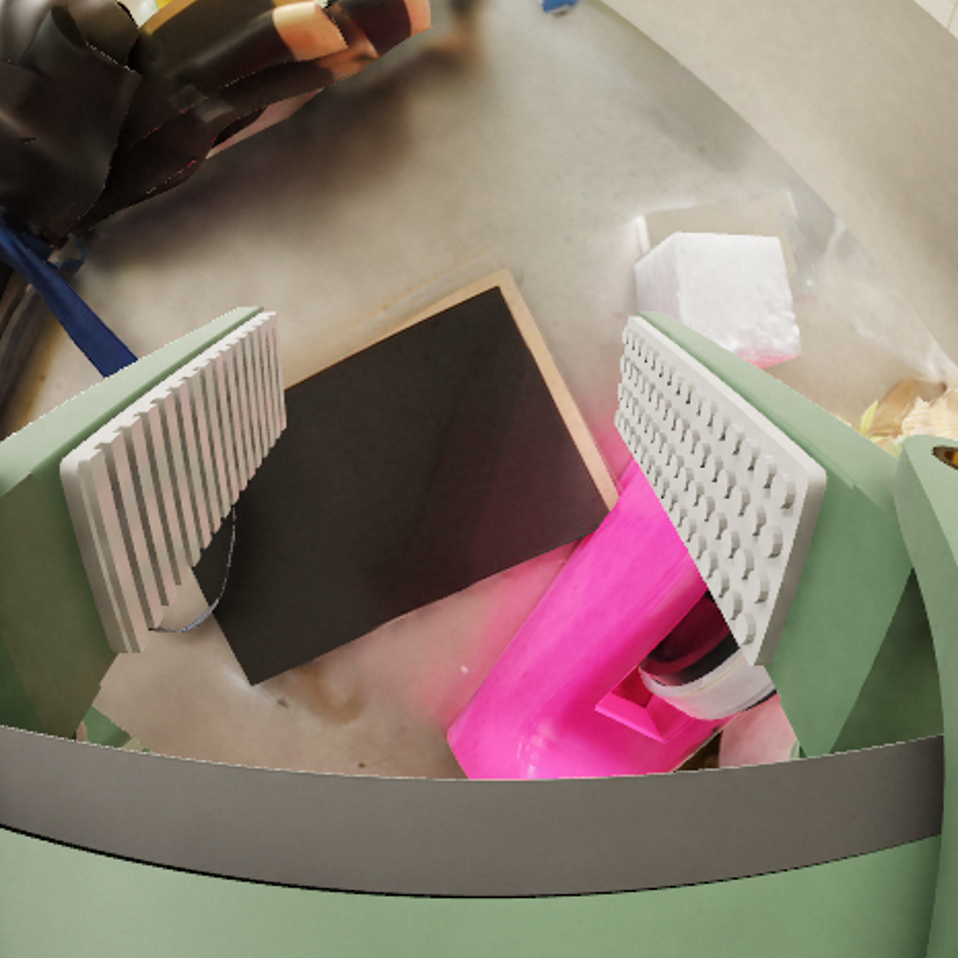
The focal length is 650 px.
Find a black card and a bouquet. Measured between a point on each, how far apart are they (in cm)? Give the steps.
Black card: at (437, 491), depth ≈ 27.3 cm
Bouquet: at (219, 19), depth ≈ 15.7 cm
Difference across the image ≈ 16.0 cm
Depth difference = 27.3 − 15.7 = 11.6 cm
Total distance = √(difference across the image² + depth difference²) = √(16.0² + 11.6²) = 19.8 cm
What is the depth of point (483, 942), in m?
0.02
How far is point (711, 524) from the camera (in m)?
0.07
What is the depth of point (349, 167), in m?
0.27
